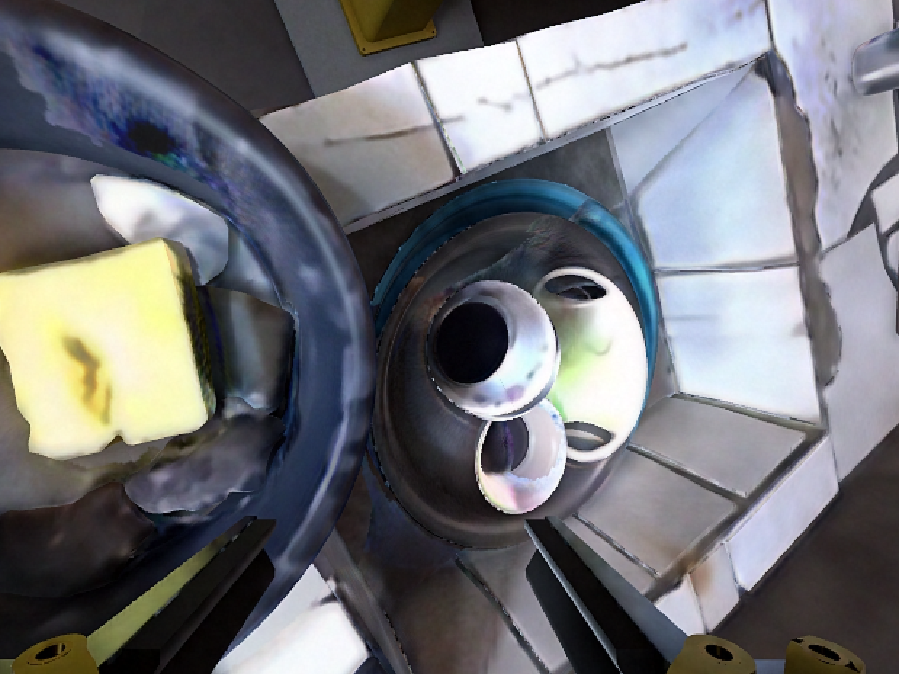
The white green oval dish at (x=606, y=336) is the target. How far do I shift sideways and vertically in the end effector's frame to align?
Go 242mm to the right and 100mm up.
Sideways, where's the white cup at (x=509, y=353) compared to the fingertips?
Approximately 119mm to the right.
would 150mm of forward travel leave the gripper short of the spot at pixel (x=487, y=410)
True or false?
true
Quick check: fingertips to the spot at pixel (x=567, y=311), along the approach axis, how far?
335mm forward.
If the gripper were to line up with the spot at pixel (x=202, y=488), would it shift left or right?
For the spot at pixel (x=202, y=488), it's left.
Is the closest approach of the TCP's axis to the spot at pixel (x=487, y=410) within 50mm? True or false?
false
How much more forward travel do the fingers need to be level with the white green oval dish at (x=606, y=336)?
330mm more.
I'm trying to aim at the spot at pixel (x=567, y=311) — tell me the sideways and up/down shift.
197mm to the right and 132mm up.
